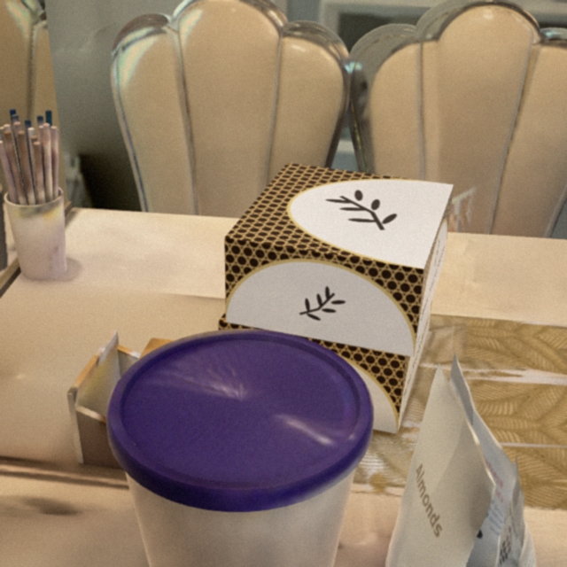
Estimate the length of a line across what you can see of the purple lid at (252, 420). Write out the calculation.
Physical size ≈ 20.5 cm
Opposite edges: (106, 420), (373, 420)
Apparent size = 373 − 106 = 267 px
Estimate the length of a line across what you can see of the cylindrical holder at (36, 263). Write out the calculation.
Physical size ≈ 7.0 cm
Opposite edges: (13, 237), (64, 232)
Apparent size = √((64 − 13)² + (237 − 232)²) = 51 px
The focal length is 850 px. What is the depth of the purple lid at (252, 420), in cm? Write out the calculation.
Distance = focal length × physical size / apparent size = 850 × 20.5 / 267 = 65.3 cm
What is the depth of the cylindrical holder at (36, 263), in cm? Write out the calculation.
Distance = focal length × physical size / apparent size = 850 × 7.0 / 51 = 116.7 cm
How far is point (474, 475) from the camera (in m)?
0.608
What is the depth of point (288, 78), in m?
1.575
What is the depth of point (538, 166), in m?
1.598
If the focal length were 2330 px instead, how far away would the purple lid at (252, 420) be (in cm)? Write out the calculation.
Distance = focal length × physical size / apparent size = 2330 × 20.5 / 267 = 178.9 cm
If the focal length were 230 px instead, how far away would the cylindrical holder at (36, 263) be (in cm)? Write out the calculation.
Distance = focal length × physical size / apparent size = 230 × 7.0 / 51 = 31.6 cm
